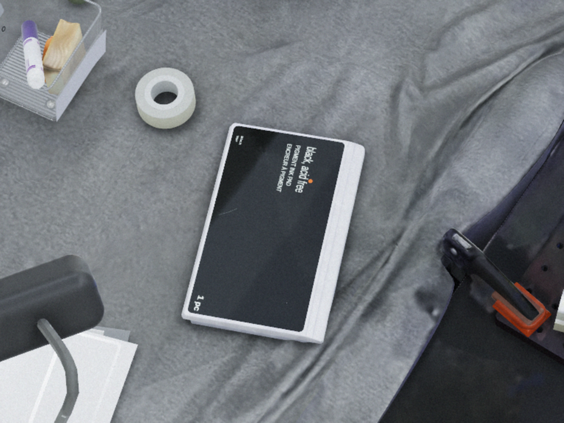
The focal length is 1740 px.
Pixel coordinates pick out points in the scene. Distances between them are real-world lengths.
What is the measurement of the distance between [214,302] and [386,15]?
33.9cm

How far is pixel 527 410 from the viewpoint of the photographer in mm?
1436

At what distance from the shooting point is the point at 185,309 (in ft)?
4.830

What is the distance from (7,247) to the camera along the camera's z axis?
152.5 centimetres

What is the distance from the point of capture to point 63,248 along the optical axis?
1.522 m

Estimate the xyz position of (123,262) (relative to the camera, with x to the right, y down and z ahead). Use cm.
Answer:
(-13.8, 4.4, 151.2)

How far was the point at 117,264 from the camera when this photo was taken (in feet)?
4.960

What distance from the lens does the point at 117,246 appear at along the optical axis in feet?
4.992

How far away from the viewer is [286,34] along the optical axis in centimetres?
161.2

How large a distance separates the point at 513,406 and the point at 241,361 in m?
0.231

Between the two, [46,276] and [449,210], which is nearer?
[46,276]

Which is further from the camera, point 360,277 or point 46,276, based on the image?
point 360,277

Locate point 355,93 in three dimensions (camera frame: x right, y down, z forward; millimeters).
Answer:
(66, -107, 1581)

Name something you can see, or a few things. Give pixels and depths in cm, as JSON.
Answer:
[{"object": "black white box", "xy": [269, 229], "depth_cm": 150.3}, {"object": "tape roll", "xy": [175, 78], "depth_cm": 157.3}]

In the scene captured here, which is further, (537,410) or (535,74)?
(535,74)

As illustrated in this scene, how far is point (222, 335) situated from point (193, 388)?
53mm

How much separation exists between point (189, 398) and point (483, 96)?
1.250 feet

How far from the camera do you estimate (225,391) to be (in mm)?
1455
